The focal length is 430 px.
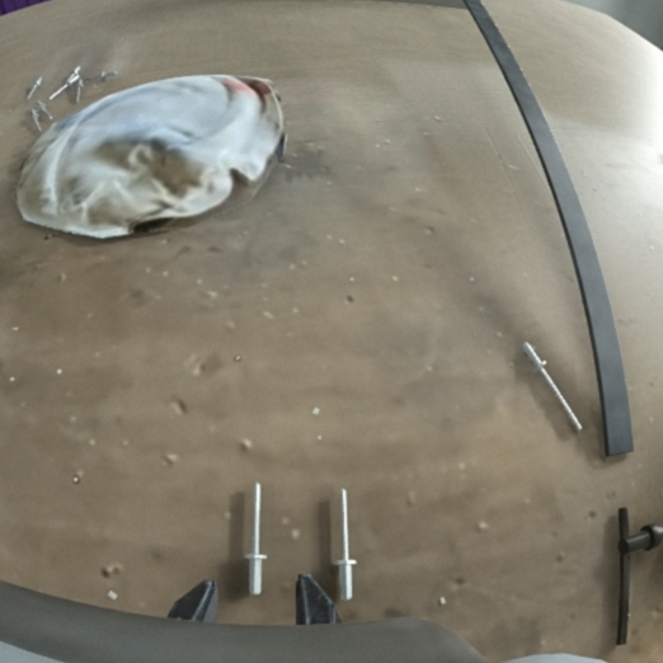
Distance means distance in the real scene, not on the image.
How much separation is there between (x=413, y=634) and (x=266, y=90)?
259 mm

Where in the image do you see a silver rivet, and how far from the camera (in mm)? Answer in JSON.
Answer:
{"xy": [255, 572], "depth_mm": 126}

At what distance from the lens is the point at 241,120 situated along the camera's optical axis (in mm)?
209

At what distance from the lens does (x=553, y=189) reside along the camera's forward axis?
0.205 m

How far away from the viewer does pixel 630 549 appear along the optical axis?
0.436 ft

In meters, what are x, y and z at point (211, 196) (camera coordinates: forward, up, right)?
(0.210, 0.071, -0.063)

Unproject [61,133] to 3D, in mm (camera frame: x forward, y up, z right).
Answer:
(215, 126, -174)

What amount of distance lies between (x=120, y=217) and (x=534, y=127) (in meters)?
0.247

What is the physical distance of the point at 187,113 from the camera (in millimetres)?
197

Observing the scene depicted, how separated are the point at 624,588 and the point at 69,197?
1.093ft

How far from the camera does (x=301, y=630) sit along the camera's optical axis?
0.076 feet

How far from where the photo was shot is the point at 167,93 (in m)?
0.198

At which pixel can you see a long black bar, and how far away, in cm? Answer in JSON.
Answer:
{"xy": [596, 319], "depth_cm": 18.0}

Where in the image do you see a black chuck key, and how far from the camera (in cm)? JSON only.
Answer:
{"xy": [629, 546], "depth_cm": 13.3}

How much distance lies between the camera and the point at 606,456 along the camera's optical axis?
161 mm

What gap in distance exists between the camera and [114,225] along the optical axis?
0.199m

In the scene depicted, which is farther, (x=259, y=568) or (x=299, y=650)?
(x=259, y=568)

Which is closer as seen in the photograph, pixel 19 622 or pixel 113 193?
pixel 19 622

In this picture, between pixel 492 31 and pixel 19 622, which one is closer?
pixel 19 622

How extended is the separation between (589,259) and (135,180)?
242 millimetres
